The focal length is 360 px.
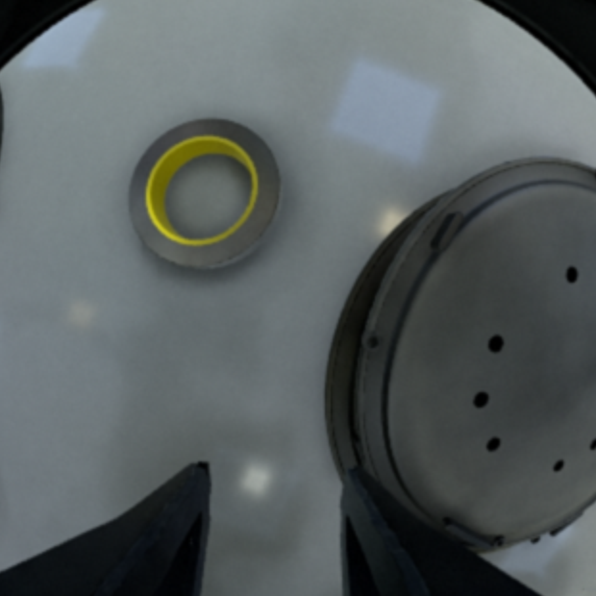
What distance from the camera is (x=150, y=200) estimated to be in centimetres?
14.2

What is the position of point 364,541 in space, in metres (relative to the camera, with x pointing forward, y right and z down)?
(0.059, 0.014, 0.047)

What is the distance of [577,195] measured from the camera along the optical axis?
126mm

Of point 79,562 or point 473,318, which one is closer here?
point 79,562

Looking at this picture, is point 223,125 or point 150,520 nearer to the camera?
point 150,520

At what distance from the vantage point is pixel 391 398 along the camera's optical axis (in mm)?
140

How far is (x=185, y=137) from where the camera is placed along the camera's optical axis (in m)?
0.141

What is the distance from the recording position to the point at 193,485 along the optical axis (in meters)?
0.072

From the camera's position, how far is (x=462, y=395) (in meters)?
0.139

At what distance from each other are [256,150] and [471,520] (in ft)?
0.675

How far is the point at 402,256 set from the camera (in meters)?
0.135

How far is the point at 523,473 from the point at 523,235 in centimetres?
11.7

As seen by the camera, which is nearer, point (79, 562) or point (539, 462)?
point (79, 562)

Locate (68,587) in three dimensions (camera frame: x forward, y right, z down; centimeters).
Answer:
(2.9, -3.1, 3.7)

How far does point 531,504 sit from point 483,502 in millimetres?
35

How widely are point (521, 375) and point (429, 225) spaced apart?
7.8 cm

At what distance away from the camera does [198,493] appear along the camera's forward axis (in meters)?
0.075
